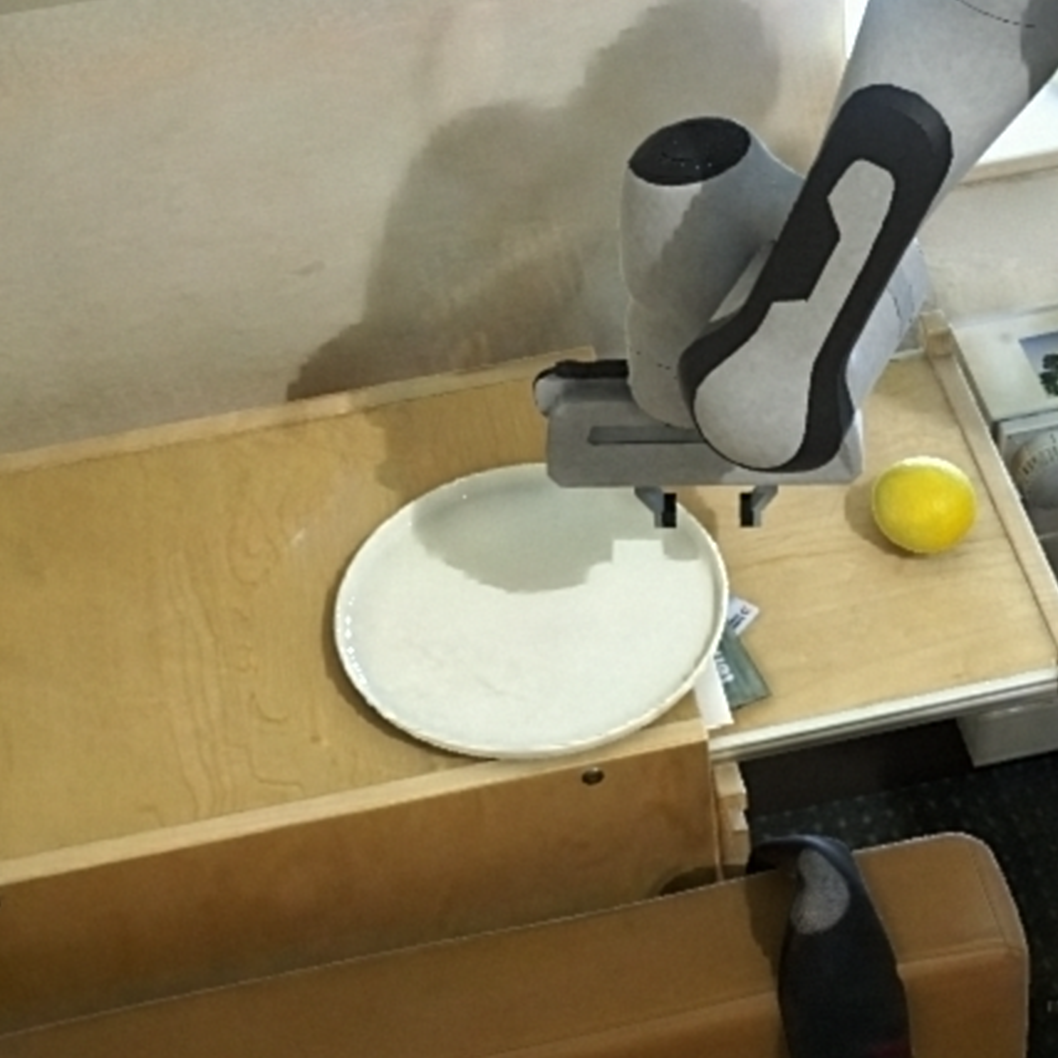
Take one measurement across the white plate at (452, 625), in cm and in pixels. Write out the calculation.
Physical size ≈ 26.4 cm
Edges: (349, 566), (705, 665)
Apparent size = sqrt((705 - 349)^2 + (665 - 566)^2) = 370 px
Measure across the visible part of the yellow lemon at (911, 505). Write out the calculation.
Physical size ≈ 7.3 cm
Edges: (872, 505), (975, 505)
Apparent size = 975 - 872 = 103 px
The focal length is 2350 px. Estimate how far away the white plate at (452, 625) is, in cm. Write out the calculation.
Depth = focal length * physical size / apparent size = 2350 * 26.4 / 370 = 167.7 cm
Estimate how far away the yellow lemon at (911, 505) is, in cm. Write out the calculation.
Depth = focal length * physical size / apparent size = 2350 * 7.3 / 103 = 166.6 cm
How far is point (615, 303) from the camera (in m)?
1.886
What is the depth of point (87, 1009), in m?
1.590
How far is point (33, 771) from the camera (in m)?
1.538
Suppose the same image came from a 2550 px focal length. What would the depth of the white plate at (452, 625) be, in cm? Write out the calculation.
Depth = focal length * physical size / apparent size = 2550 * 26.4 / 370 = 181.9 cm
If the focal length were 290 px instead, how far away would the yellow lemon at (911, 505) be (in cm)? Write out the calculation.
Depth = focal length * physical size / apparent size = 290 * 7.3 / 103 = 20.6 cm
